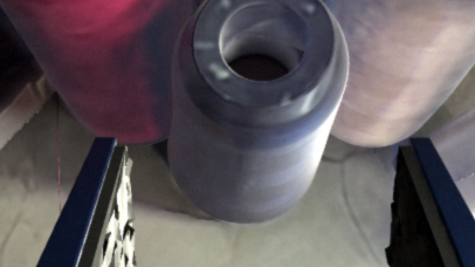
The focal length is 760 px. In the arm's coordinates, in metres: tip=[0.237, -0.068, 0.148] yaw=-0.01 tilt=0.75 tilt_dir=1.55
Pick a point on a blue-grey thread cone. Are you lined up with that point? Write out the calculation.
Blue-grey thread cone: pixel (266, 142)
Spot straight below the gripper: (252, 258)
Offset right in the picture ≈ 0.002 m
Offset up in the picture ≈ 0.015 m
Picture right, in the arm's axes = (cos(yaw), sin(yaw)) = (cos(-0.01), sin(-0.01)) = (1.000, -0.010)
Picture up, in the arm's axes = (-sin(yaw), cos(yaw)) = (0.010, 1.000)
Move = offset right × picture right + offset up × picture up = 0.002 × (1.000, -0.010) + 0.015 × (0.010, 1.000) = (0.002, 0.015) m
New position = tip + move = (0.237, -0.068) + (0.002, 0.015) = (0.239, -0.053) m
Distance to move = √(0.002² + 0.015²) = 0.015 m
Lined up (within 0.02 m)? 0.015 < 0.02, so yes
